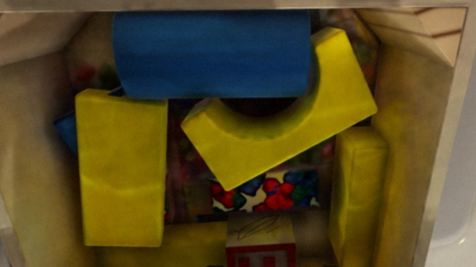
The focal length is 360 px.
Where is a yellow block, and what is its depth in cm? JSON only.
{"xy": [136, 215], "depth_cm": 14.0}
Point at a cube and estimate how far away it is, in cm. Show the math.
Location: (257, 252)
Edges: (226, 256), (295, 254)
Size in pixels = √((295 - 226)² + (256 - 254)²) = 69 px
Real size ≈ 2.9 cm
Distance from the camera = focal length × real size / size in pixels = 360 × 2.9 / 69 = 15.1 cm
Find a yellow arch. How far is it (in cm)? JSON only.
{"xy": [233, 154], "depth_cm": 12.5}
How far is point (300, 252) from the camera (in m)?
0.191
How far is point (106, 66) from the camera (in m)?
0.138
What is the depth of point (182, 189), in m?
0.163
